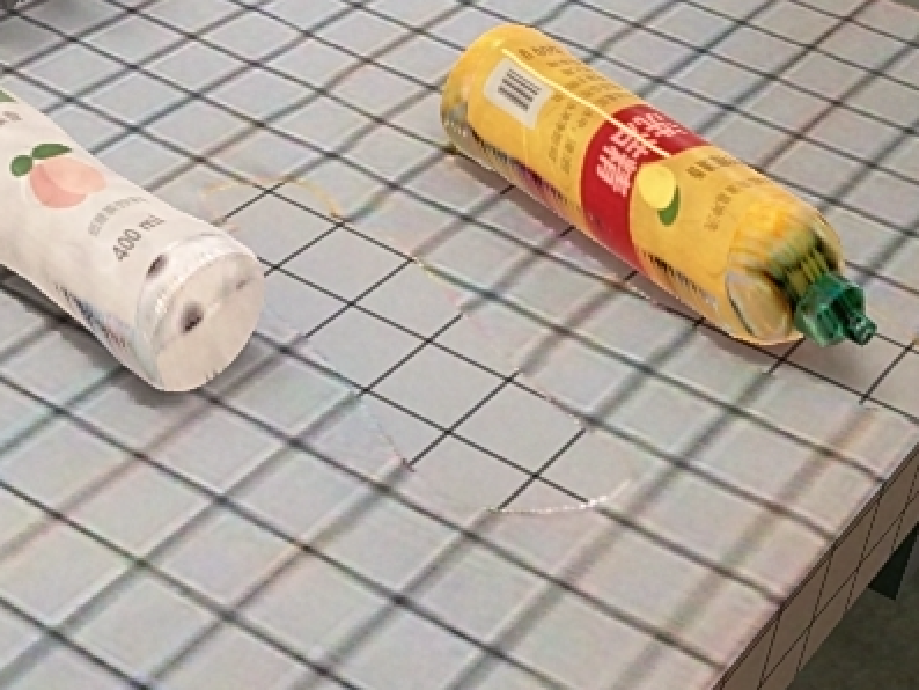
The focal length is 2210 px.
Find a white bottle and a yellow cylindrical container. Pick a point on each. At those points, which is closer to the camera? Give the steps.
White bottle: pixel (149, 279), depth: about 82.7 cm
Yellow cylindrical container: pixel (519, 89), depth: about 99.7 cm
Comparison: 82.7 < 99.7
Closer: white bottle
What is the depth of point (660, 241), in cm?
93.6
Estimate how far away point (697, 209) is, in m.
0.926
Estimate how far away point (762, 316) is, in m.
0.910
